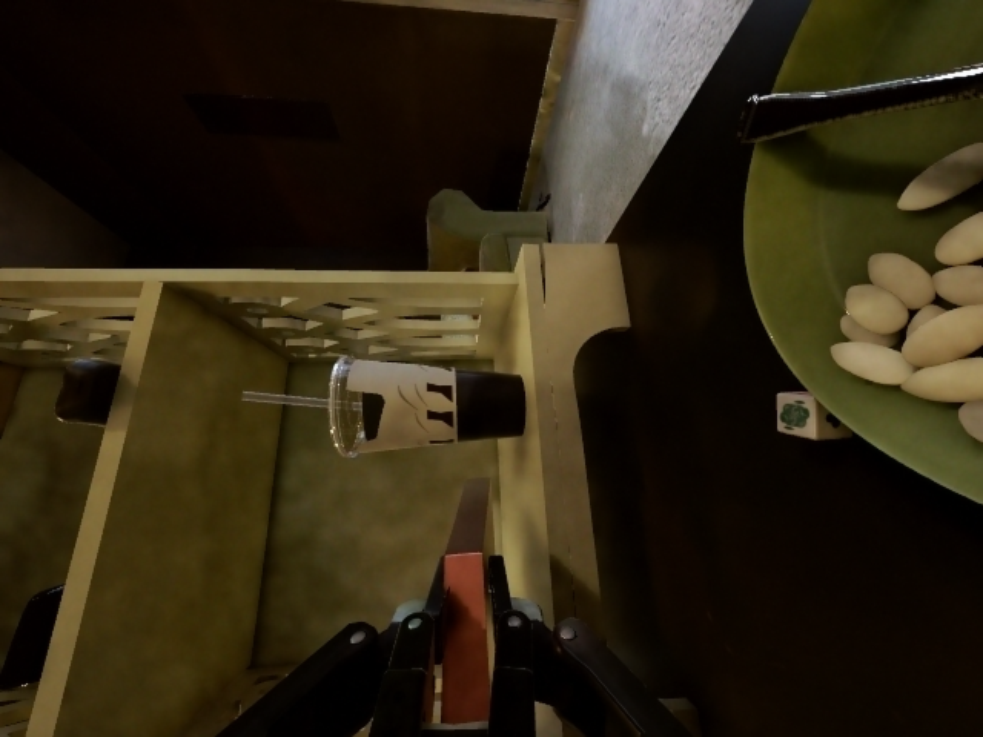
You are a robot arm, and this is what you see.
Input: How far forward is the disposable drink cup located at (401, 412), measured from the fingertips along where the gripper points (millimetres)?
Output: 118
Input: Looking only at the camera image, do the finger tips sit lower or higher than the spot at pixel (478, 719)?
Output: higher
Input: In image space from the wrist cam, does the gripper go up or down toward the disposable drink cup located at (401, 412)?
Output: up
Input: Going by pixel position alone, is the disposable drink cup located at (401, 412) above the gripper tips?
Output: yes
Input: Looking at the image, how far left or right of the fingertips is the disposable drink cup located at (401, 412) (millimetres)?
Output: left by 63
